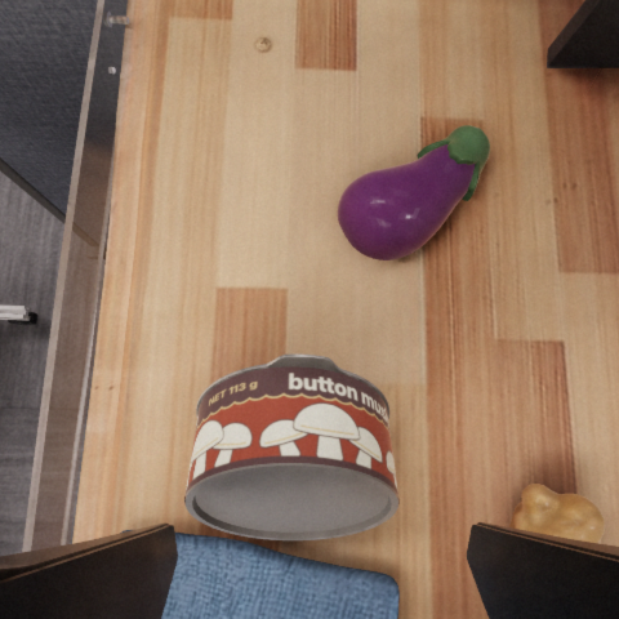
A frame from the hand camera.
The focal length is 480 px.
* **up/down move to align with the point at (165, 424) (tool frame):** Down 1.8 centimetres
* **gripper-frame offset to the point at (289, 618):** Left 1.0 centimetres; down 7.1 centimetres; forward 2.8 centimetres
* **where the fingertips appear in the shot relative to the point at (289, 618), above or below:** Above
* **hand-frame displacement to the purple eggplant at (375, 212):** Right 2.5 centimetres; up 6.1 centimetres; forward 10.7 centimetres
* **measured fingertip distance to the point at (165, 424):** 9.6 centimetres
